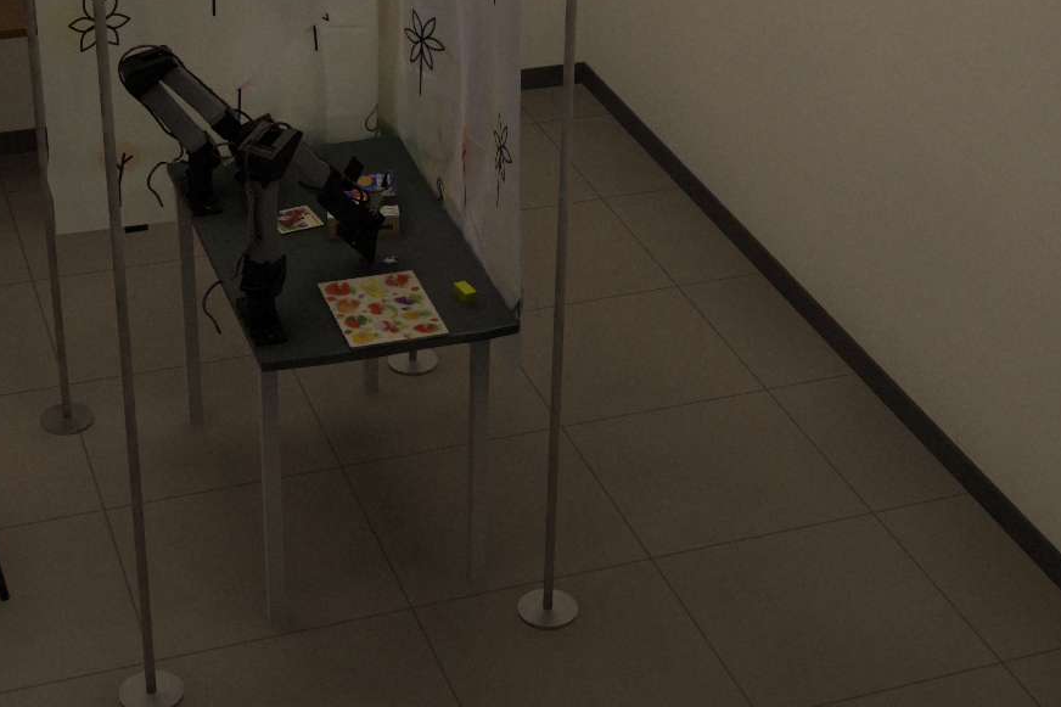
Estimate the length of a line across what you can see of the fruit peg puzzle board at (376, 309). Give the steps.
Physical size ≈ 21.7 cm
Edges: (333, 316), (430, 302)
Size in pixels = √((430 − 333)² + (316 − 302)²) = 98 px
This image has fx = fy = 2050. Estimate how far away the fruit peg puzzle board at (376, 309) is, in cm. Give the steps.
Distance from the camera = focal length × physical size / size in pixels = 2050 × 21.7 / 98 = 453.9 cm
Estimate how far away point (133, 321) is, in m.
5.849
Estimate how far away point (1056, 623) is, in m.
4.761
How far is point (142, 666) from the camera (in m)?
4.537
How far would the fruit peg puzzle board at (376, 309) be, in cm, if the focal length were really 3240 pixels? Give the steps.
Distance from the camera = focal length × physical size / size in pixels = 3240 × 21.7 / 98 = 717.4 cm
